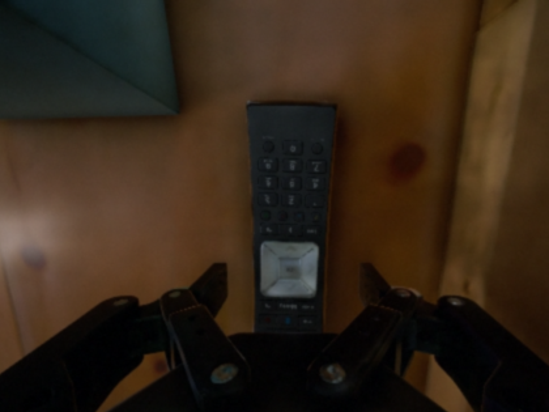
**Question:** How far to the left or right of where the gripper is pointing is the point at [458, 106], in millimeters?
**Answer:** right 104 mm

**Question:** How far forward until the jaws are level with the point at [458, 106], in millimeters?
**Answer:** 15 mm

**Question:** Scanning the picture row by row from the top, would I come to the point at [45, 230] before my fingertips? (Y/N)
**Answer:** Y

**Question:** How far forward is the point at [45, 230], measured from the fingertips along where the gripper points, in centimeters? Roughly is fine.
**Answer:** 2 cm

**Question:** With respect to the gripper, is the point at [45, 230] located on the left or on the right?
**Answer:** left

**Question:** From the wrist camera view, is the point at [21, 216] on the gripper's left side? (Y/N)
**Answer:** Y

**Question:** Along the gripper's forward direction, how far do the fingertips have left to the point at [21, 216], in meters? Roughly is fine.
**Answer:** 0.02 m

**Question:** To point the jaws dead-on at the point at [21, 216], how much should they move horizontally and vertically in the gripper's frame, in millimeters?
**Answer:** left 188 mm, up 33 mm

